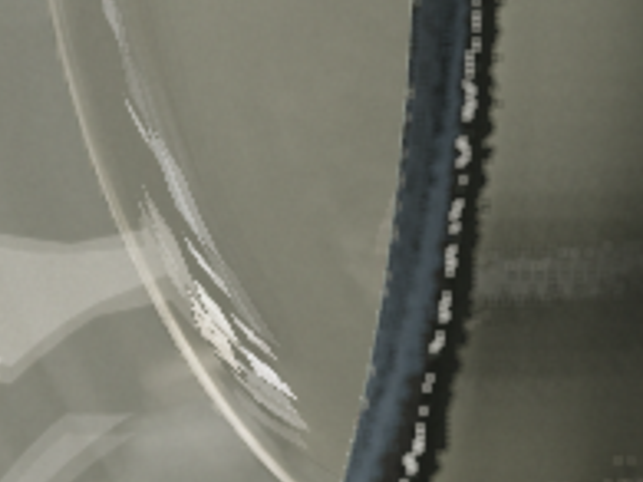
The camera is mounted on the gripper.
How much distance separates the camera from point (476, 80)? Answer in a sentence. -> From the viewpoint of this photo, point (476, 80) is 13.9 cm away.
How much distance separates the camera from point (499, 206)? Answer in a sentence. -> From the viewpoint of this photo, point (499, 206) is 13.5 cm away.
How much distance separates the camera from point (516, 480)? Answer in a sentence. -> From the viewpoint of this photo, point (516, 480) is 13.2 cm away.
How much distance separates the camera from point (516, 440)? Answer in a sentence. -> From the viewpoint of this photo, point (516, 440) is 13.2 cm away.
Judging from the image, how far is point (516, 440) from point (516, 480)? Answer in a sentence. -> Measured in 3D, the distance from point (516, 440) to point (516, 480) is 0.3 cm.
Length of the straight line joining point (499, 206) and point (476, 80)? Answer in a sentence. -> Measured in 3D, the distance from point (499, 206) to point (476, 80) is 1.0 cm.
